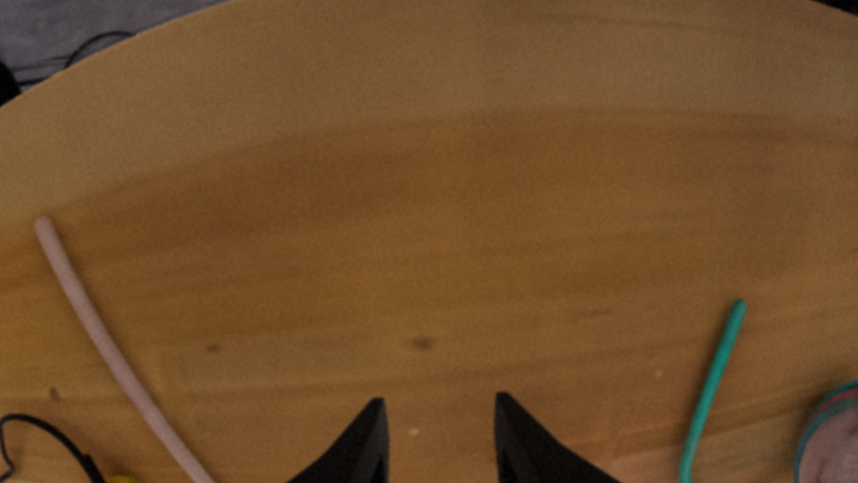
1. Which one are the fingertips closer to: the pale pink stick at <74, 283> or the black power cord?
the pale pink stick
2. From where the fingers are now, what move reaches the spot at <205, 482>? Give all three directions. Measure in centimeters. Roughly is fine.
11 cm left / 9 cm down / 4 cm forward
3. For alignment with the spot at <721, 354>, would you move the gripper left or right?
right
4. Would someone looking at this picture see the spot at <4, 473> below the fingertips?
yes
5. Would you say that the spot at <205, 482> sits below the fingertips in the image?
yes
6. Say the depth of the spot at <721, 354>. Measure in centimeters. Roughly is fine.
16 cm
